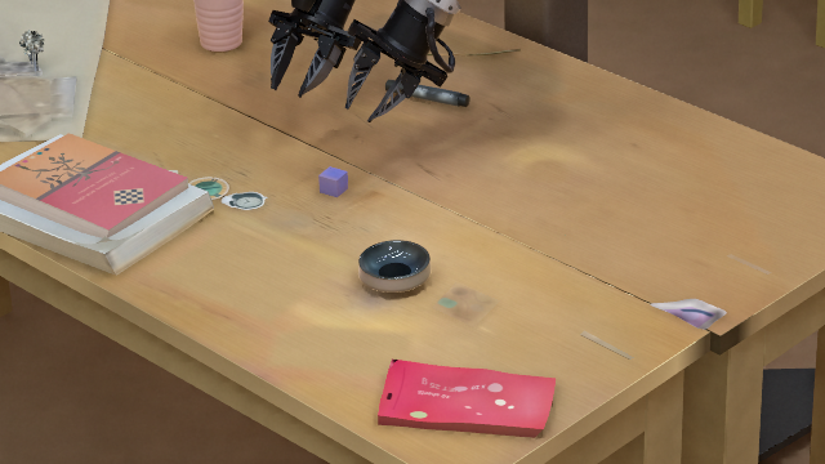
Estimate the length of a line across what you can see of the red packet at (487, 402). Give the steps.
Physical size ≈ 20.6 cm
Edges: (382, 391), (550, 409)
Apparent size = √((550 − 382)² + (409 − 391)²) = 169 px
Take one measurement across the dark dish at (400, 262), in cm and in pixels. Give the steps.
Physical size ≈ 9.3 cm
Edges: (358, 266), (430, 266)
Apparent size = 430 − 358 = 72 px
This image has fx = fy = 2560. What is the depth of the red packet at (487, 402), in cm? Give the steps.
Distance from the camera = focal length × physical size ÷ apparent size = 2560 × 20.6 ÷ 169 = 312.0 cm
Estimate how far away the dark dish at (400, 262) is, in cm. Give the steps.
Distance from the camera = focal length × physical size ÷ apparent size = 2560 × 9.3 ÷ 72 = 330.7 cm
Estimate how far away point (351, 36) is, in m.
3.58
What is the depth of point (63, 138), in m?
3.60
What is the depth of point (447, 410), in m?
3.08
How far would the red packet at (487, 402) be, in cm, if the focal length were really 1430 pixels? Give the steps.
Distance from the camera = focal length × physical size ÷ apparent size = 1430 × 20.6 ÷ 169 = 174.3 cm
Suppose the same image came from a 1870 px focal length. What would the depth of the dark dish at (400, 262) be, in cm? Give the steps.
Distance from the camera = focal length × physical size ÷ apparent size = 1870 × 9.3 ÷ 72 = 241.5 cm
